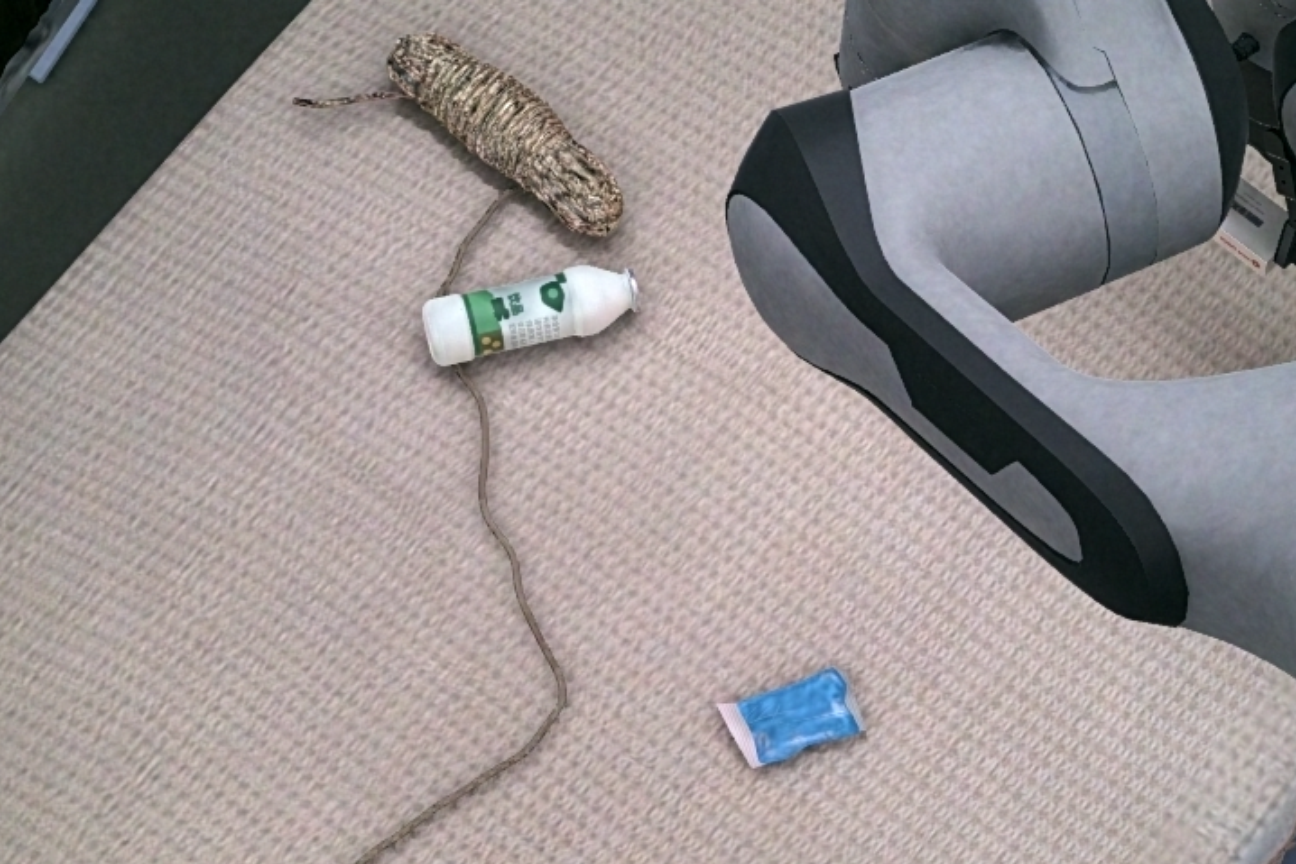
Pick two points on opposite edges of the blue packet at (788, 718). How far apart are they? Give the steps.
Real size ≈ 6.7 cm
Edge pixels: (732, 737), (855, 698)
Size in pixels = √((855 − 732)² + (737 − 698)²) = 129 px
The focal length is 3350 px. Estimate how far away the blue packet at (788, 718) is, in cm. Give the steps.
Distance from the camera = focal length × real size / size in pixels = 3350 × 6.7 / 129 = 174.0 cm
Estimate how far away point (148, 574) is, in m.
1.755
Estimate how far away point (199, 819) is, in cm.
169.9
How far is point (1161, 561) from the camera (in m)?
1.007
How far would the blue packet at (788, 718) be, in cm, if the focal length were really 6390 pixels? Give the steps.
Distance from the camera = focal length × real size / size in pixels = 6390 × 6.7 / 129 = 331.9 cm
